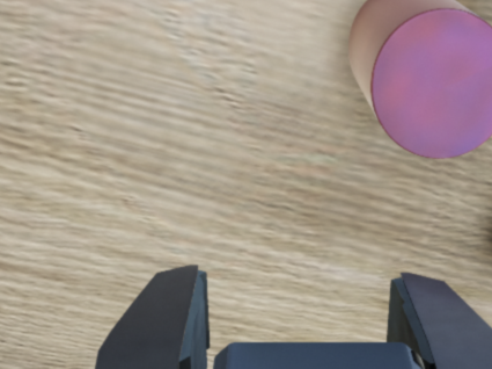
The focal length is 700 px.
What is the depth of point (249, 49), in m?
0.213
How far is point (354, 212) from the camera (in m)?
0.239
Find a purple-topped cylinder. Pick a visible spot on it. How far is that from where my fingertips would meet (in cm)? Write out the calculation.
Where the fingertips would meet: pixel (298, 305), depth ≈ 16.7 cm
Purple-topped cylinder: pixel (425, 95), depth ≈ 18.1 cm
Ahead = object depth - fingertip depth = 18.1 - 16.7 = 1.4 cm
Right of the fingertips ≈ 3.3 cm
Down from the fingertips ≈ -5.2 cm
Straight-line distance = √(ahead² + right² + down²) = √(1.4² + 3.3² + (-5.2)²) = 6.3 cm
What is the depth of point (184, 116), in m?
0.221
